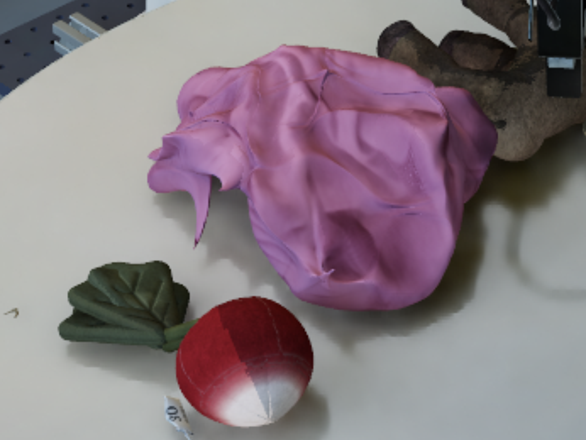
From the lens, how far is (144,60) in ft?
7.082

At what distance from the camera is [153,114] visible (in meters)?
2.105

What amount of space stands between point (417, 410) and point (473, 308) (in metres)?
0.101

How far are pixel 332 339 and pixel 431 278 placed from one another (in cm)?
6.8

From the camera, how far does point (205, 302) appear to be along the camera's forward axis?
1938 millimetres

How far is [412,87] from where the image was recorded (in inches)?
77.76

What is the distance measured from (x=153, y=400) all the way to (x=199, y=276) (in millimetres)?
120

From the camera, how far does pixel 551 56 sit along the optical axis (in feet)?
6.493

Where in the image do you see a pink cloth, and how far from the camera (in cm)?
[288,139], 193.8 cm

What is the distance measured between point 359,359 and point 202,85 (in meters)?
0.266

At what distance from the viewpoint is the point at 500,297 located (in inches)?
76.06

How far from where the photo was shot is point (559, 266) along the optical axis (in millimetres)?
1955

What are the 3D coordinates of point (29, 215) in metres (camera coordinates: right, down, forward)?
(-0.163, -0.003, 2.017)

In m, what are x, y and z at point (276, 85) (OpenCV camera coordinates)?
(-0.010, -0.082, 1.969)

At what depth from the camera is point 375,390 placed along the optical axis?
1.864 m

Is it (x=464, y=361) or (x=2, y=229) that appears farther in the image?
(x=2, y=229)
